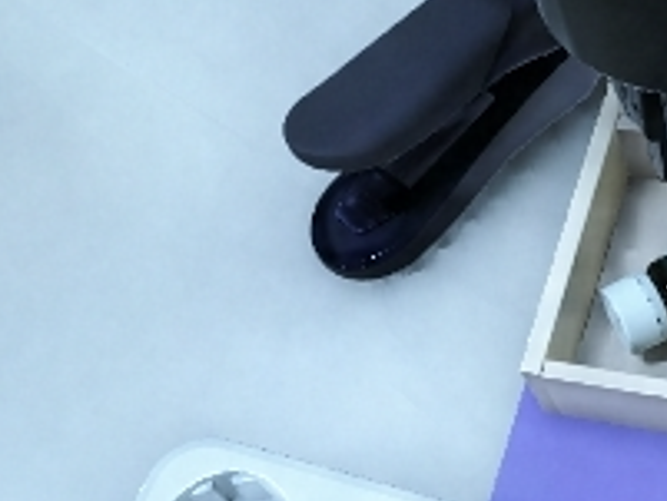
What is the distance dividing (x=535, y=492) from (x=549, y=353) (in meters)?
0.043

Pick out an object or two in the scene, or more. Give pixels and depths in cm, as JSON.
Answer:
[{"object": "black stapler", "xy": [406, 94], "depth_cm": 40.9}]

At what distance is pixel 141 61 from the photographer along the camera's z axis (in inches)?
20.99

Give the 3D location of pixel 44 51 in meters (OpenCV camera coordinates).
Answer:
(-0.106, -0.075, 0.550)

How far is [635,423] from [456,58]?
12.4cm

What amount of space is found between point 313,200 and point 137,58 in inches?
4.13

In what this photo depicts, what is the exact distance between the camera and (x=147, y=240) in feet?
1.590

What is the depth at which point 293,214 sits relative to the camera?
472mm

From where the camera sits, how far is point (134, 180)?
19.74 inches

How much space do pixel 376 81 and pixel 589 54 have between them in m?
0.150

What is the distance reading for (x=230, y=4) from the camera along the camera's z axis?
1.759 ft

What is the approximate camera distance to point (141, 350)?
0.460 m

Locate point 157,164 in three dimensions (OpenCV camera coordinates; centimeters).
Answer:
(-6.0, -3.0, 50.3)

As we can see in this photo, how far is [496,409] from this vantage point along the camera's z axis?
40.7 centimetres

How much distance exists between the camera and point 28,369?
0.469 m
